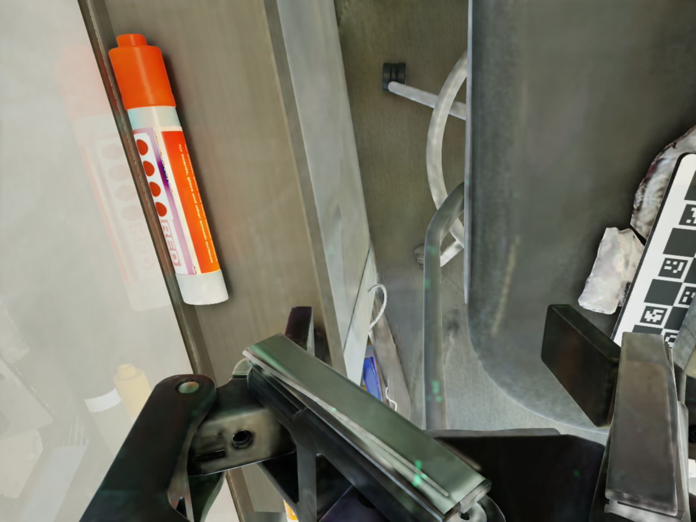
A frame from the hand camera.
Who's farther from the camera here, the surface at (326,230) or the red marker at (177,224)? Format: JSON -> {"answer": "surface at (326,230)"}
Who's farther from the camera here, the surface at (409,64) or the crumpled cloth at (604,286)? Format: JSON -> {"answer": "surface at (409,64)"}
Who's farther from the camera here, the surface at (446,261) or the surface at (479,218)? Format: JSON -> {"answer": "surface at (446,261)"}
